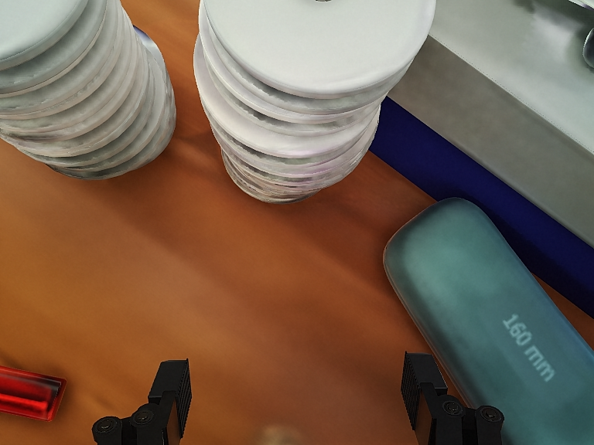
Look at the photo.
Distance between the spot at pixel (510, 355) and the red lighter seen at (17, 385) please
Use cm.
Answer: About 24.1cm.
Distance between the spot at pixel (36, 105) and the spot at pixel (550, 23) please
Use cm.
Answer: About 18.1cm.
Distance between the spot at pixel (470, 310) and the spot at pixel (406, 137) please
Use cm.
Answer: About 9.2cm.
